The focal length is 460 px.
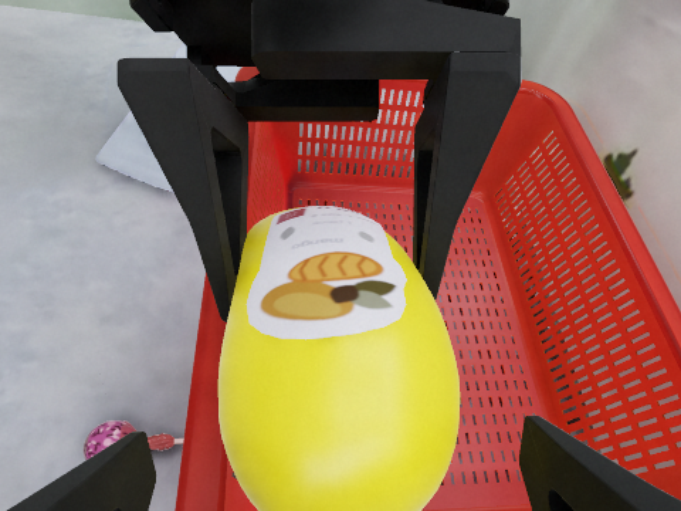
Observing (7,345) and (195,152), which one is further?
(7,345)

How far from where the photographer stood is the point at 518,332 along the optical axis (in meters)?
0.356

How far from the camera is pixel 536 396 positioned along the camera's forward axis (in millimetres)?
327

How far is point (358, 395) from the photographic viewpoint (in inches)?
3.64

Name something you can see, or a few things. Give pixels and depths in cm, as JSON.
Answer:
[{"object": "yellow mango", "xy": [375, 452], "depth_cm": 8.8}]

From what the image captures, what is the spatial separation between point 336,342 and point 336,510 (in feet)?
0.105

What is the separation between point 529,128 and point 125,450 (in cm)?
38.7

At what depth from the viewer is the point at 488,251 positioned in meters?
0.405

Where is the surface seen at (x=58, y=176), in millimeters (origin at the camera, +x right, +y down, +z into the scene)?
(-237, -67, 397)

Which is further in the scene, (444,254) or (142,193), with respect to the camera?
(142,193)

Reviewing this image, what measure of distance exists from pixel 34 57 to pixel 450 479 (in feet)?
1.804

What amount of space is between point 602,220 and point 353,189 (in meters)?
0.207

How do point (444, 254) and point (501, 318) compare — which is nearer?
point (444, 254)

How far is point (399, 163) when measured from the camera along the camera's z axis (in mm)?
413

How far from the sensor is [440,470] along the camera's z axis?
0.313ft

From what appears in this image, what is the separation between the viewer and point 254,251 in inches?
5.72

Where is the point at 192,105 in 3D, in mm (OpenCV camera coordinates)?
(-39, -39, 122)

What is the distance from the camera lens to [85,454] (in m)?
0.260
